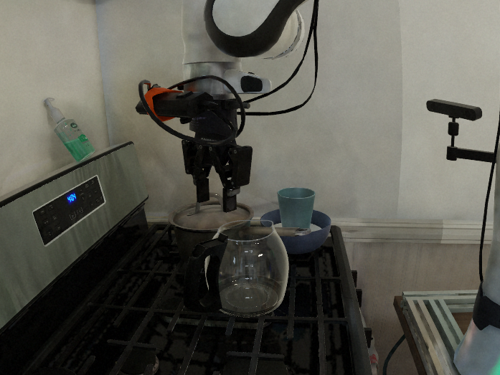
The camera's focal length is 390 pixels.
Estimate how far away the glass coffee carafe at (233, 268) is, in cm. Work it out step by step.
True size ~ 17.9 cm
Edge pixels: (186, 268), (289, 268)
Size in the image = 289 - 186 = 103 px
Depth = focal length * true size / size in the image = 390 * 17.9 / 103 = 67.8 cm
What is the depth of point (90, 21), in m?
1.031
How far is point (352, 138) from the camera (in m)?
1.021
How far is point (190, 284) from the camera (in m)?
0.628
